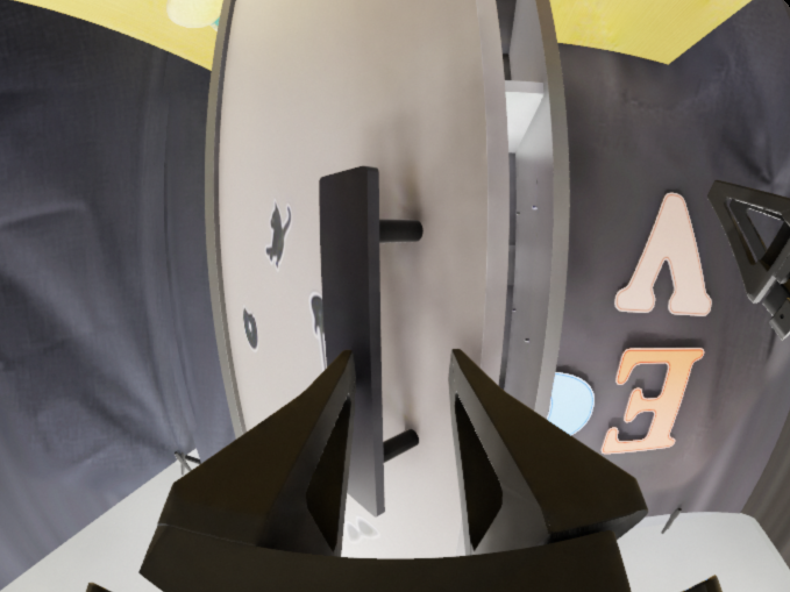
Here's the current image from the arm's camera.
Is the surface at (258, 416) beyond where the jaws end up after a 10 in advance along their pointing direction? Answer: No
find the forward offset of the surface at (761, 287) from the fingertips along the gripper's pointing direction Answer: Still 0.6 in.
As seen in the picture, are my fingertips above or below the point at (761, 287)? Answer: The fingertips appear below the point at (761, 287) in the picture.
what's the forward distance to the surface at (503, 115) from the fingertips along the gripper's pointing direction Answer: 1.6 in.
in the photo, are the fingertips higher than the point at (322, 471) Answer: Yes.
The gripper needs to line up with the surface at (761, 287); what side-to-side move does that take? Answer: 7.8 in right to line up with the surface at (761, 287).
